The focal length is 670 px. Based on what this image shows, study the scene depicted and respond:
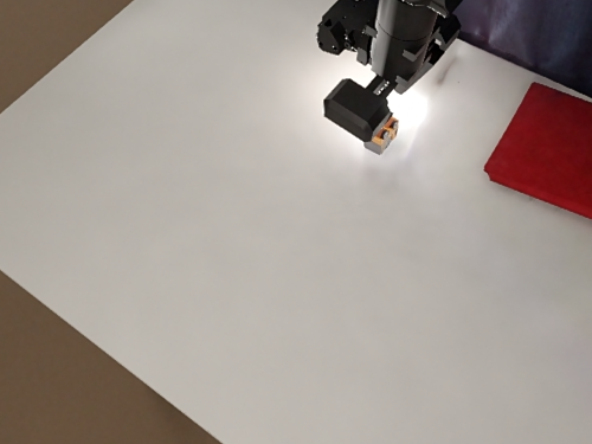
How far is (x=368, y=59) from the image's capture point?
69.8 cm

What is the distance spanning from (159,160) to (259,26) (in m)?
0.26

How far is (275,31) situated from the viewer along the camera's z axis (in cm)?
97.3

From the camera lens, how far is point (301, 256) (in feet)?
2.53

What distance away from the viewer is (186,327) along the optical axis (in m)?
0.74

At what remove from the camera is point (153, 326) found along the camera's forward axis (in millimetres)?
752

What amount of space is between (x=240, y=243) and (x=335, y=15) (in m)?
0.28

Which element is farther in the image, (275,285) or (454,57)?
(454,57)

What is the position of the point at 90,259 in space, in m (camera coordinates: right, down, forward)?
(-0.239, 0.045, 0.810)

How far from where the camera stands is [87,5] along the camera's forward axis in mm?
2227

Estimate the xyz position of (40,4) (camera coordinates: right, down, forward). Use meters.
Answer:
(-0.806, -0.691, 2.259)

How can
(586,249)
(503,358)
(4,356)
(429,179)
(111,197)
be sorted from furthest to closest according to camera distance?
(4,356) → (111,197) → (429,179) → (586,249) → (503,358)

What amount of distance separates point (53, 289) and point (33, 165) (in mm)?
192

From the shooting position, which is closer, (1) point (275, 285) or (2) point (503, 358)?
(2) point (503, 358)

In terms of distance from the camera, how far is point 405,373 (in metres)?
0.68

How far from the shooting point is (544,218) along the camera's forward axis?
0.75 meters

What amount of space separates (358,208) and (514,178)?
0.613 feet
